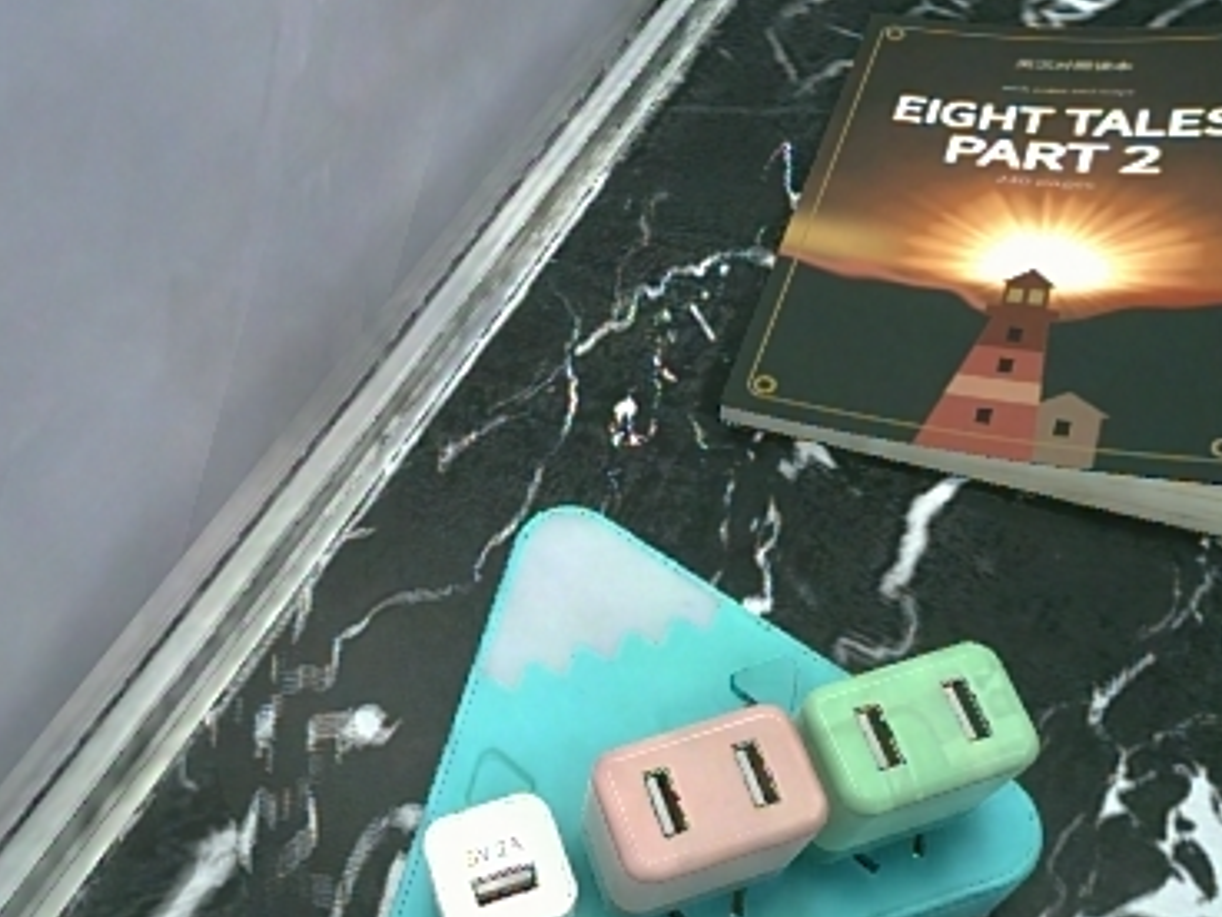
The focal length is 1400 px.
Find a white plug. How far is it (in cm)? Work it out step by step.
Pixel: (499, 852)
Opposite edges: (439, 904), (567, 861)
Span in pixels = √((567 − 439)² + (904 − 861)²) = 135 px
True span ≈ 2.6 cm
Distance = focal length × true span / span in pixels = 1400 × 2.6 / 135 = 27.0 cm
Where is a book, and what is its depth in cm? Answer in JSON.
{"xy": [1110, 194], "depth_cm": 44.4}
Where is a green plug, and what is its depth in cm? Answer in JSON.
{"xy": [904, 739], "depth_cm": 26.5}
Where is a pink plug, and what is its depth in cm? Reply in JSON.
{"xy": [725, 809], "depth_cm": 26.0}
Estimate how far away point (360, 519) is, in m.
0.412
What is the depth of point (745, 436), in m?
0.417
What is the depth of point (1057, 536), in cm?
38.5
